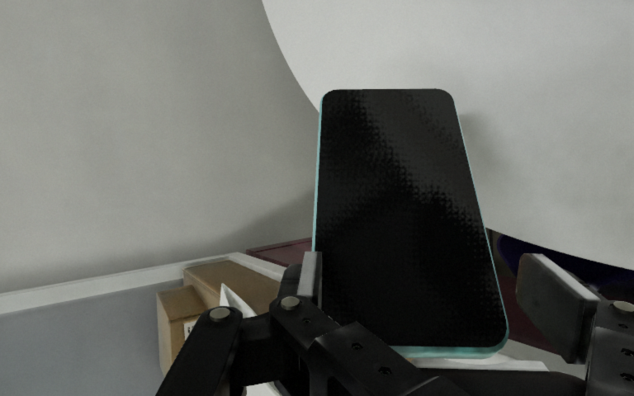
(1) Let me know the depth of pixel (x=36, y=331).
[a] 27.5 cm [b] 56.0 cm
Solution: b
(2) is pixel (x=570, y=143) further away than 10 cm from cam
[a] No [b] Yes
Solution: b
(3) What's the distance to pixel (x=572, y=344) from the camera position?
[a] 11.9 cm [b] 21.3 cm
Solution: a
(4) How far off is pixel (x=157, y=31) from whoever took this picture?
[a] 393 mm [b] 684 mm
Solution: b
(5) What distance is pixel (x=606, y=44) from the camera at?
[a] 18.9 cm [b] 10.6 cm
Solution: a
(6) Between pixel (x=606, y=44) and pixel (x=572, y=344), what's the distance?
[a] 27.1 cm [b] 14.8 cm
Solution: b
